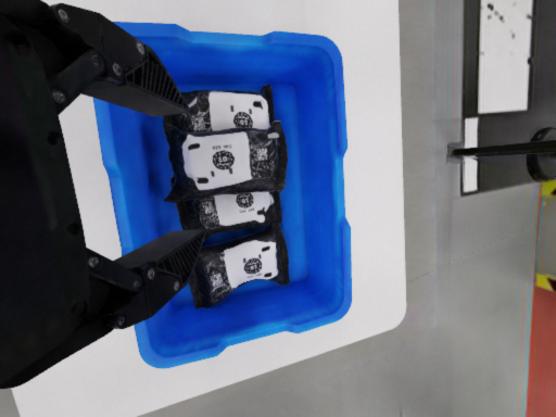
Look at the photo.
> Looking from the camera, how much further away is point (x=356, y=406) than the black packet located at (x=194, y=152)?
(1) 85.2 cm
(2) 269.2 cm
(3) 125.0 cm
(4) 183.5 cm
3
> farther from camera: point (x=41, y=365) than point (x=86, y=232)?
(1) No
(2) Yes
1
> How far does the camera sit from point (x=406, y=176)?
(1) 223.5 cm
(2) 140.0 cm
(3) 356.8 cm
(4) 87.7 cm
2
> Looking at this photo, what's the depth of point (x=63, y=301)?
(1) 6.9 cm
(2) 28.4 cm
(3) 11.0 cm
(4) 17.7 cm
1
